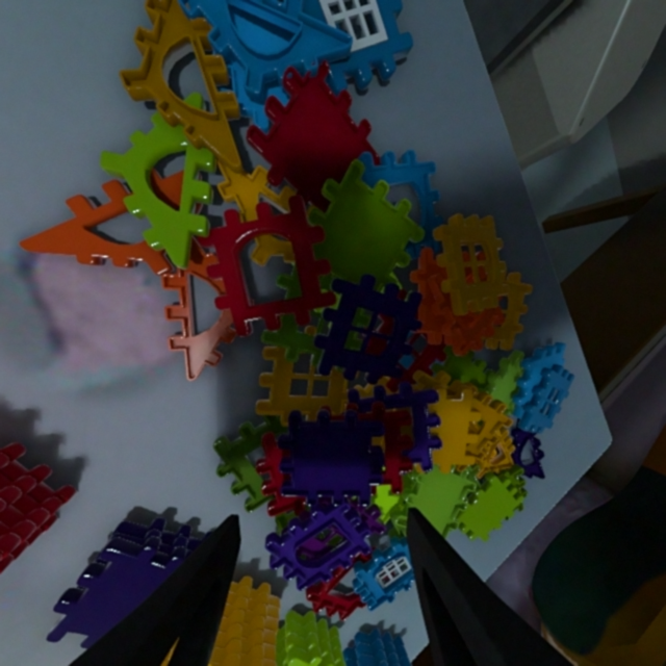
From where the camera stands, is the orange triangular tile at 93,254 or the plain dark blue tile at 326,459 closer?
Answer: The orange triangular tile is closest.
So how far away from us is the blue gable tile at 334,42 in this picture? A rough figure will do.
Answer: 10 centimetres.
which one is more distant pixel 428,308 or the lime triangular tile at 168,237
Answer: Pixel 428,308, I'd say.
